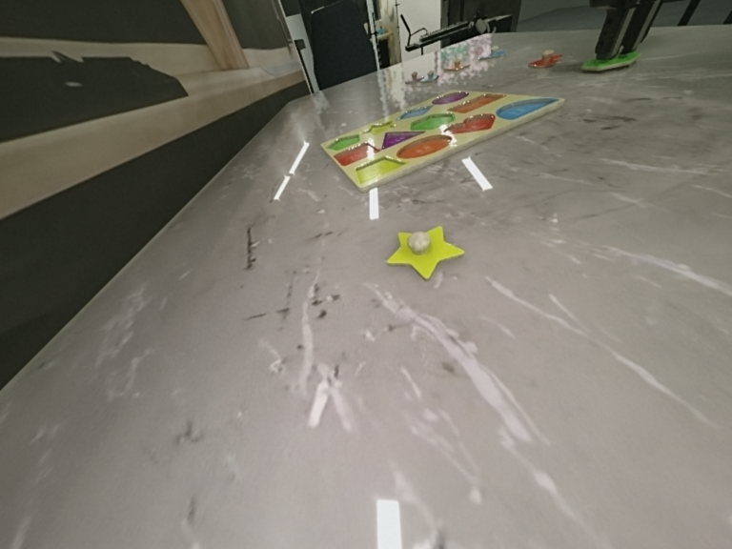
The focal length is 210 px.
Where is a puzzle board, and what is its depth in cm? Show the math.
Position in the image: (470, 116)
Edges: (339, 169), (521, 95)
Span in pixels = √((521 − 339)² + (169 − 95)²) = 196 px
True span ≈ 22.5 cm
Distance from the camera = focal length × true span ÷ span in pixels = 210 × 22.5 ÷ 196 = 24.1 cm
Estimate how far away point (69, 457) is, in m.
0.101
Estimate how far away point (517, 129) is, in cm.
20.7
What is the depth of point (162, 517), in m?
0.077
